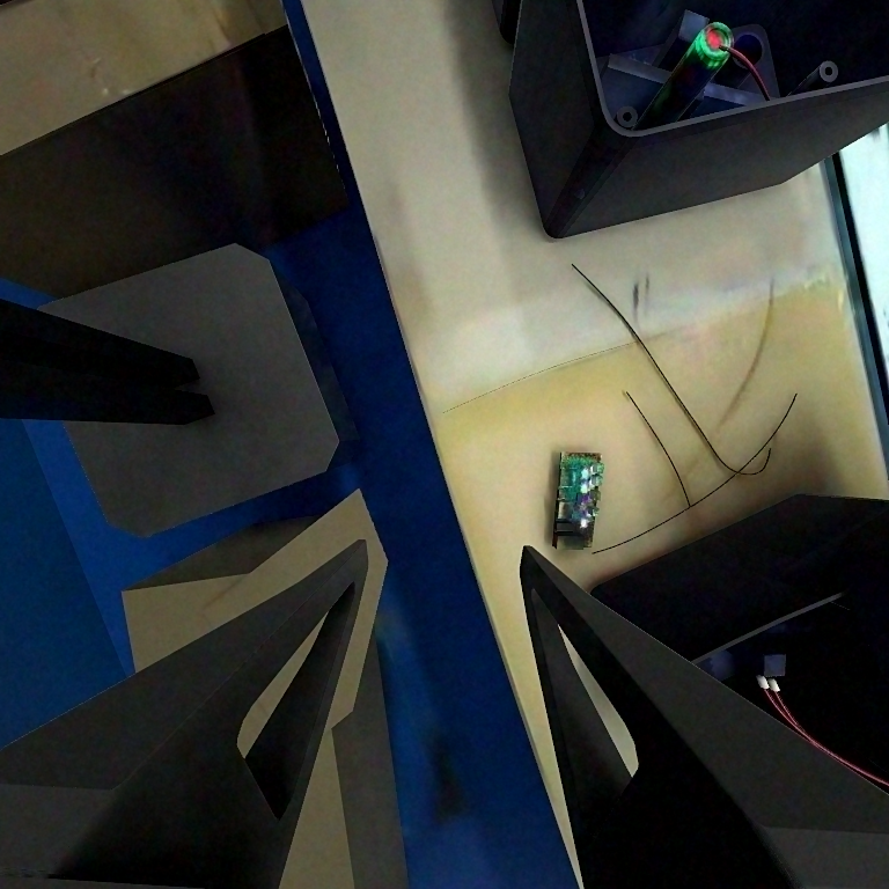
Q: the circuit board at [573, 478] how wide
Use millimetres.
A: Roughly 34 millimeters
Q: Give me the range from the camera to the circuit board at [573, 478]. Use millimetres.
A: Roughly 208 millimeters
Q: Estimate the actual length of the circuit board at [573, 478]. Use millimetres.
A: Roughly 77 millimeters
